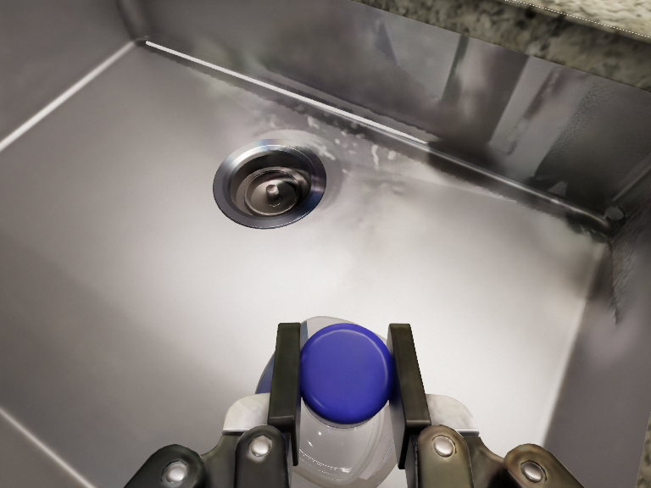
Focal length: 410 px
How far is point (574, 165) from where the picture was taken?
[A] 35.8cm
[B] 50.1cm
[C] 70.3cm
[A]
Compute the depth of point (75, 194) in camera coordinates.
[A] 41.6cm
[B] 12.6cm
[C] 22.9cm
[A]
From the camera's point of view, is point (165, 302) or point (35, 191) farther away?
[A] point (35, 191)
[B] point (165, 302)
[A]
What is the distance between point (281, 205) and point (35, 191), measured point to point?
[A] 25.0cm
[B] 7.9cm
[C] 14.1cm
[A]
